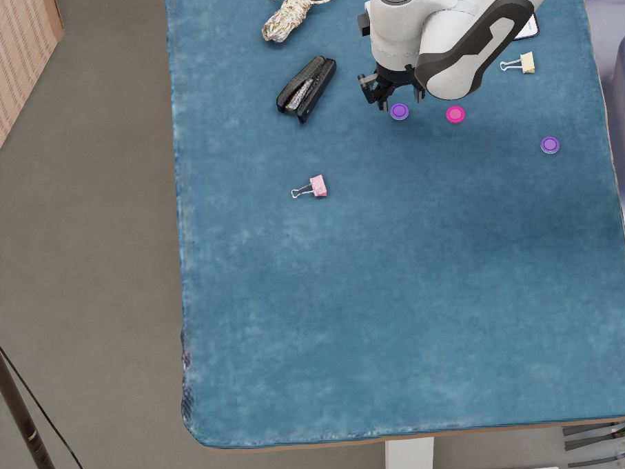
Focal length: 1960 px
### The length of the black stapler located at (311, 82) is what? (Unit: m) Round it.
around 0.1 m

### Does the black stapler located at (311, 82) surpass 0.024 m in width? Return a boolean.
true

